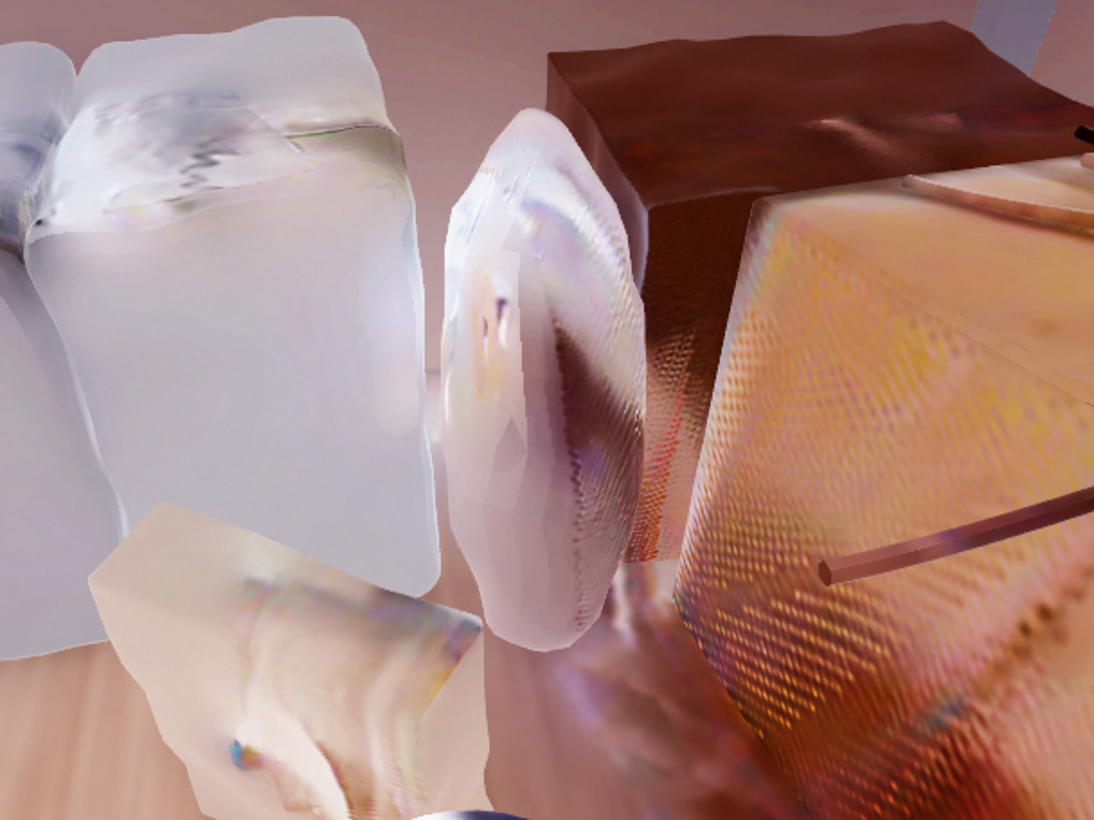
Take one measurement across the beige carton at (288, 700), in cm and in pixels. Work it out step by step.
True span ≈ 17.2 cm
Opposite edges: (108, 633), (483, 774)
Apparent span = √((483 - 108)² + (774 - 633)²) = 401 px
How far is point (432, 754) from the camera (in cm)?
33.7
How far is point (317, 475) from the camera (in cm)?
50.3
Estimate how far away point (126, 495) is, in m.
0.499
